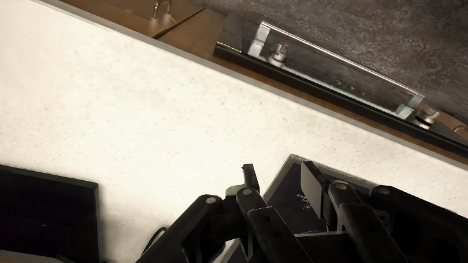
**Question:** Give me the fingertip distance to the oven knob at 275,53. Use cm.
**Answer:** 32.9 centimeters.

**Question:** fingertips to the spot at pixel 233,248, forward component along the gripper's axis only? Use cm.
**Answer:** 21.1 centimeters.

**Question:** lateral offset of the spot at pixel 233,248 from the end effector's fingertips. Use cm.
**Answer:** Left 2.5 centimeters.

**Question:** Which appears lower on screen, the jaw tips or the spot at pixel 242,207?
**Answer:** The spot at pixel 242,207.

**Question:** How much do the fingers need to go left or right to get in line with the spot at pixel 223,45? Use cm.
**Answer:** Left 3.9 centimeters.

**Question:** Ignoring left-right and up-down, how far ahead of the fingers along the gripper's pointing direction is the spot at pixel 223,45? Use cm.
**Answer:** 26.1 centimeters.

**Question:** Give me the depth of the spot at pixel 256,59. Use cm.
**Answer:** 40.2 centimeters.

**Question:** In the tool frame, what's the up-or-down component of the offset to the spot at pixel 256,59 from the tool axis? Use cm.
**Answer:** Up 8.6 centimeters.

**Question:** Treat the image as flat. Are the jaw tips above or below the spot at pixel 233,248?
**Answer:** Above.

